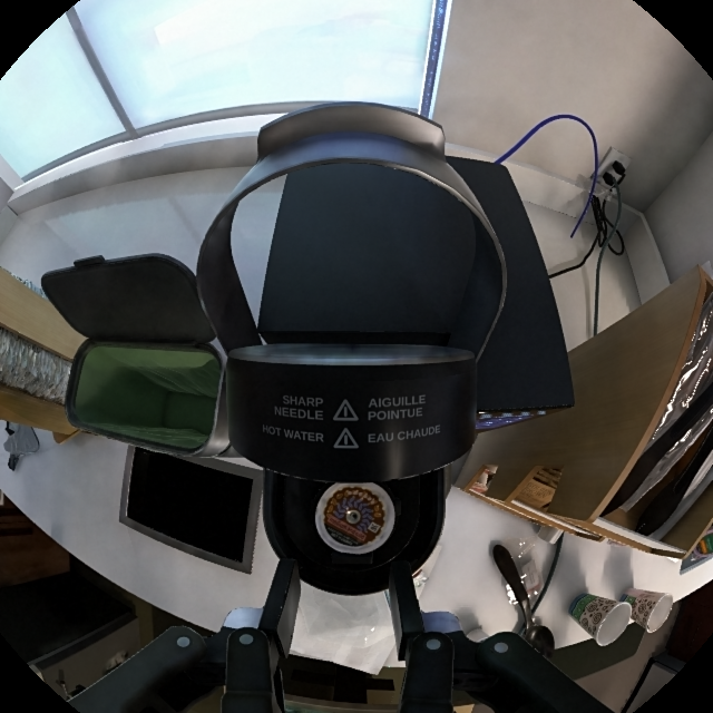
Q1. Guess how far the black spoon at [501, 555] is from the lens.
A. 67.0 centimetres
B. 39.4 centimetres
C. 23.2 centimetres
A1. B. 39.4 centimetres

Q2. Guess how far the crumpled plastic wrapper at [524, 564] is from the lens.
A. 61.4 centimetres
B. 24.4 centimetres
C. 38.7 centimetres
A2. C. 38.7 centimetres

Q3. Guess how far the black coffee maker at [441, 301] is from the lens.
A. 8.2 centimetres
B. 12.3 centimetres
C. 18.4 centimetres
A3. C. 18.4 centimetres

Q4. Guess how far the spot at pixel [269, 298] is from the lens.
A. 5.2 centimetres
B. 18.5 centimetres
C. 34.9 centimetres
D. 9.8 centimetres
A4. B. 18.5 centimetres

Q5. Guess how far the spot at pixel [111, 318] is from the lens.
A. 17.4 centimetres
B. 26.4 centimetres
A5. B. 26.4 centimetres

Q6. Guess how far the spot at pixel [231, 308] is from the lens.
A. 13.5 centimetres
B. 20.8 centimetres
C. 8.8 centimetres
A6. A. 13.5 centimetres

